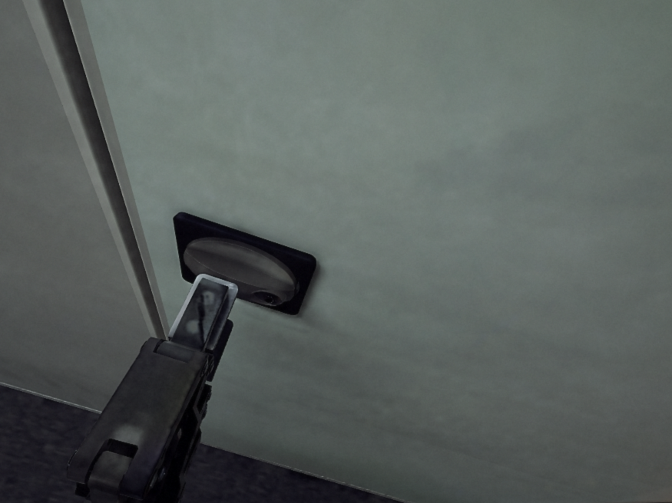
1. Would you say the surface at (383,41) is behind the surface at (550,332), depth-wise, from the camera's view? (Y/N)
N
2. Would you say the surface at (534,19) is behind the surface at (190,401), depth-wise, from the camera's view? (Y/N)
N
3. Would you say the surface at (354,450) is behind the surface at (424,445), depth-wise, from the camera's view? (Y/N)
Y
4. what depth is the surface at (140,385) at
Report lengths in mm. Reply in plain English.
From where the picture was taken, the surface at (140,385) is about 175 millimeters away.
